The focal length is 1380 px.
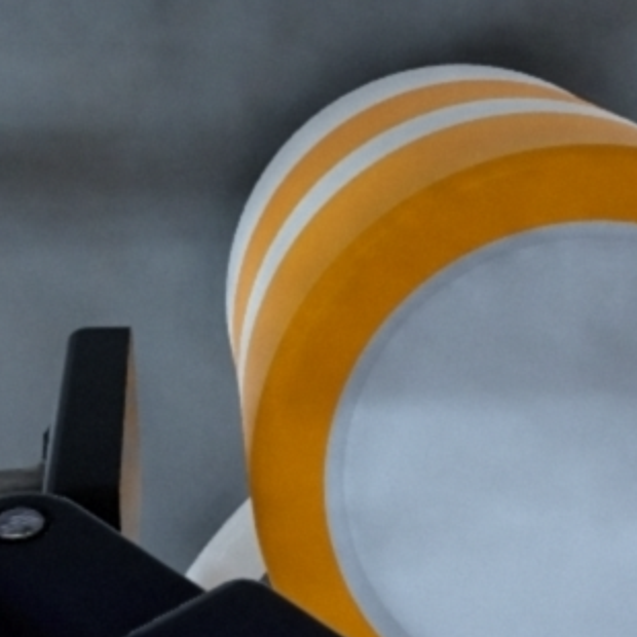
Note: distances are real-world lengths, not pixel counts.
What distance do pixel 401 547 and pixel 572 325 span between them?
0.090 ft

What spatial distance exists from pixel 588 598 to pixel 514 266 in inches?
1.37

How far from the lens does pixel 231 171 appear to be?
0.211 meters

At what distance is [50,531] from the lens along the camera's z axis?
111 millimetres

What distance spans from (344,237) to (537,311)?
0.020 meters

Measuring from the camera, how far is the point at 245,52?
0.206 meters

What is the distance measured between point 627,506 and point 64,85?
0.362 feet

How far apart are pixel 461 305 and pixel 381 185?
16mm

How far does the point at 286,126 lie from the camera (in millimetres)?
210

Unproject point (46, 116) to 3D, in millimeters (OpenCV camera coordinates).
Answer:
(-41, -31, 207)

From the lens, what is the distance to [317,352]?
5.17 inches

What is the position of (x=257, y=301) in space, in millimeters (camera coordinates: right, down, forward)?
(-7, -2, 159)

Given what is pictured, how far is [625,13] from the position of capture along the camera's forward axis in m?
0.208

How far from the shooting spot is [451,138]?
0.145 metres

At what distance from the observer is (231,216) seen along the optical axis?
21.2 centimetres

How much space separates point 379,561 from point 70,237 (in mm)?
93

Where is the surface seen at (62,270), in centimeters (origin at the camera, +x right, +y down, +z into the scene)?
(-3.9, -0.7, 21.3)

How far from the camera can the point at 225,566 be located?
206 millimetres
